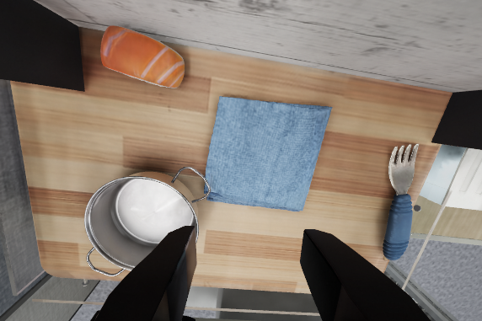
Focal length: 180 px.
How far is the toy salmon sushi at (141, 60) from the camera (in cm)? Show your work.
Physical size ≈ 3.0 cm
Edge pixels: (135, 78), (150, 37)
Size in pixels = √((150 - 135)² + (78 - 37)²) = 44 px
Distance = focal length · physical size / size in pixels = 180 · 3.0 / 44 = 12.3 cm
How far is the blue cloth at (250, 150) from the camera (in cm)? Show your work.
Physical size ≈ 10.5 cm
Edge pixels: (209, 146), (317, 159)
Size in pixels = √((317 - 209)² + (159 - 146)²) = 109 px
Distance = focal length · physical size / size in pixels = 180 · 10.5 / 109 = 17.3 cm
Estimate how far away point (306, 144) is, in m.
0.169
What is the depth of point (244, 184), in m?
0.177
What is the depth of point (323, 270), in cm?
6.6
